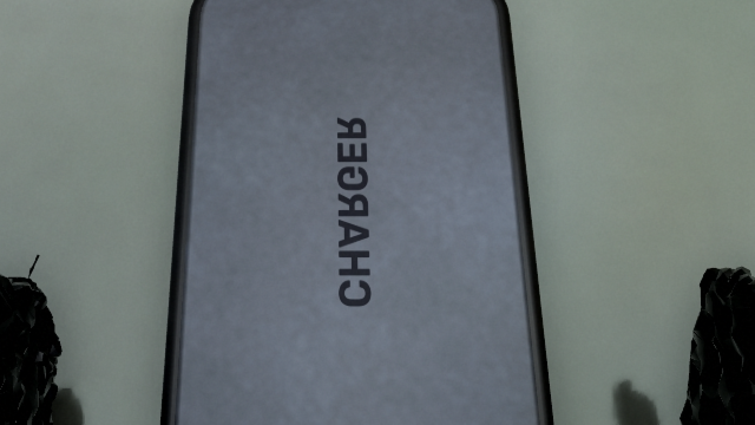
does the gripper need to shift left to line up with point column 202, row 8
Yes

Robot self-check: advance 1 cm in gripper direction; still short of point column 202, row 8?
Yes

